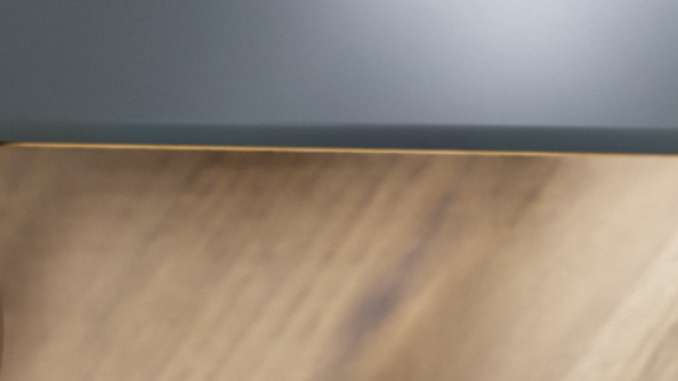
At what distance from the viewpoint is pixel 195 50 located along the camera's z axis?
62 mm

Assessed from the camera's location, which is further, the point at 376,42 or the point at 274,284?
the point at 274,284

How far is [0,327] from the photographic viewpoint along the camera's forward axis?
9.6 cm

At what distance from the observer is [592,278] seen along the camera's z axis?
0.701 feet

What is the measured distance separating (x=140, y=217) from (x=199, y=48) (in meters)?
0.14

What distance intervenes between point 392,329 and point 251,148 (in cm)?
14.9

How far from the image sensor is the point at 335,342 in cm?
20.9

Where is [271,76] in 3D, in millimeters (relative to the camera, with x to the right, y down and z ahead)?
(-3, -6, 62)

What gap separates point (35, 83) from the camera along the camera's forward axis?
0.06 m

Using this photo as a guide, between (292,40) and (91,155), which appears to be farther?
(91,155)

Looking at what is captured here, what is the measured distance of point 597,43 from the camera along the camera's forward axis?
6.1 centimetres

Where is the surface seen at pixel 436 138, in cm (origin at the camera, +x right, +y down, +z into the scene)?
(0.5, -0.3, 6.3)

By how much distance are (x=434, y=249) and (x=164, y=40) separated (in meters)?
0.15

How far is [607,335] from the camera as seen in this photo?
0.714 feet

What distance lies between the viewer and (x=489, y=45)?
62 mm

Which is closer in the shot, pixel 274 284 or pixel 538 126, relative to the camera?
pixel 538 126

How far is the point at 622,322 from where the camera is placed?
217 millimetres

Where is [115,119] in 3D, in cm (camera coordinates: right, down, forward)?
(-1.1, -0.4, 6.3)

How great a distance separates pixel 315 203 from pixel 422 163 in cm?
1.9

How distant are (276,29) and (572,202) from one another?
0.15 m
